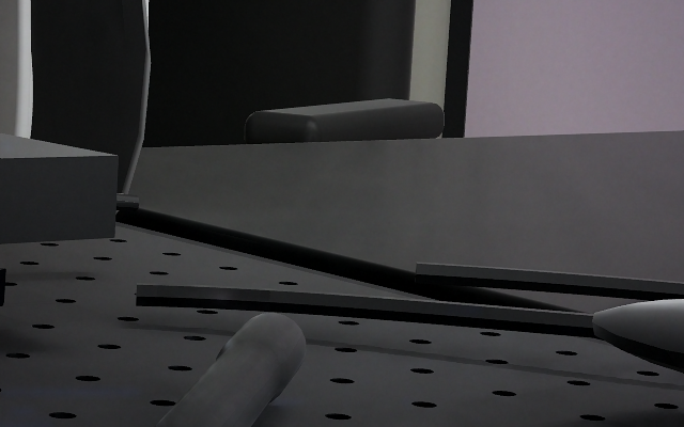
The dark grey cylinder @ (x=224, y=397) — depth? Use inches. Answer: 18.1 inches
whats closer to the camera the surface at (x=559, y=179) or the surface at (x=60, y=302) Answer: the surface at (x=60, y=302)
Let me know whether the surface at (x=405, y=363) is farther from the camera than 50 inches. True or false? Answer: false
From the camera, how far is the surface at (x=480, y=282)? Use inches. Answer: 27.0 inches
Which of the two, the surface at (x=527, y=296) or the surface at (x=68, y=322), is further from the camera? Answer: the surface at (x=527, y=296)
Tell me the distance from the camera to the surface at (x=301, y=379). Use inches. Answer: 22.8 inches
